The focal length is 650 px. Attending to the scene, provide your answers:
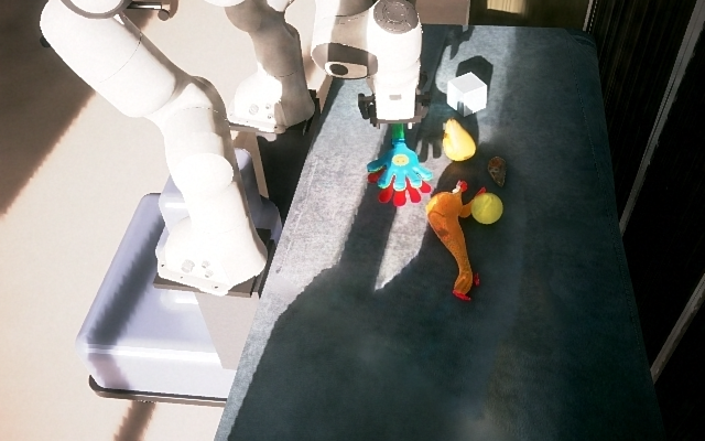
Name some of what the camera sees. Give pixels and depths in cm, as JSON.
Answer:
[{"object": "green handled toy", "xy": [400, 163], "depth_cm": 130.5}, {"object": "yellow pear", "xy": [454, 139], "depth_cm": 148.4}, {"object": "yellow green ball", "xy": [481, 212], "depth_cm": 134.3}, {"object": "orange rubber chicken", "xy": [437, 215], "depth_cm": 132.6}, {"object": "white cube", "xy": [464, 93], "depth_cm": 158.8}]

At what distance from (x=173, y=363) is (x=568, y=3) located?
151.8 centimetres

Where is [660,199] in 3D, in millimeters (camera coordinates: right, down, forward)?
(709, -49, 1495)

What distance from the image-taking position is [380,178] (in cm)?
128.3

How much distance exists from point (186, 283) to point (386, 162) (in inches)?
18.42

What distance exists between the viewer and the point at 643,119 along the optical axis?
160.4cm

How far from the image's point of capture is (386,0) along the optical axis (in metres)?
0.996

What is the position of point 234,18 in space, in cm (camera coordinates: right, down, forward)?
(-24.8, -42.4, 136.0)

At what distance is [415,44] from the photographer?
1.015m

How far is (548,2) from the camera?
199.2cm

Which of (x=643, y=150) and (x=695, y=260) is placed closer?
(x=695, y=260)

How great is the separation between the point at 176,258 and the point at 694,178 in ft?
3.419

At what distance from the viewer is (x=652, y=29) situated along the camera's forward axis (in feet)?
4.994

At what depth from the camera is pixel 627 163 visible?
1.720 m

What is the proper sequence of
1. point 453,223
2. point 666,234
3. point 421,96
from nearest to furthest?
point 421,96 → point 453,223 → point 666,234

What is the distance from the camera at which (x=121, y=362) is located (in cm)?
164.0

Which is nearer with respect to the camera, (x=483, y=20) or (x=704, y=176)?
(x=704, y=176)

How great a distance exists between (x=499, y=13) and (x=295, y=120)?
3.061 ft
